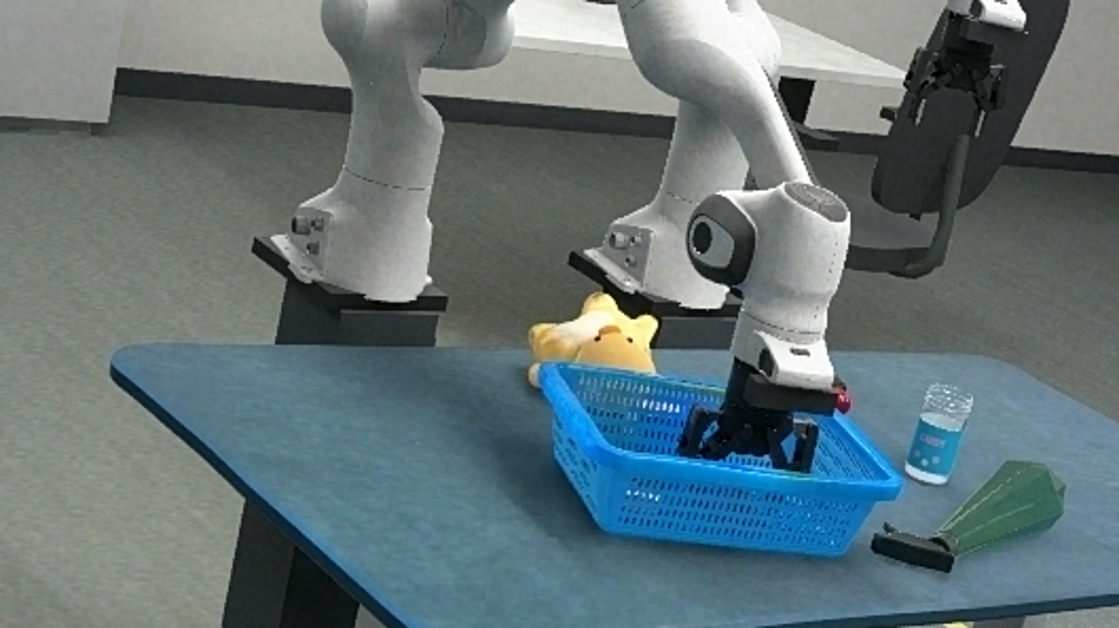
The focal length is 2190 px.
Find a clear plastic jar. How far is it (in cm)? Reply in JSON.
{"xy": [944, 423], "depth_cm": 256.7}
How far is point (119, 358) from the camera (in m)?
2.319
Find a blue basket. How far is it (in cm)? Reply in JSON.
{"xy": [811, 521], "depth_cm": 224.5}
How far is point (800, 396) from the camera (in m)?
2.166
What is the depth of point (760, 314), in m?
2.175
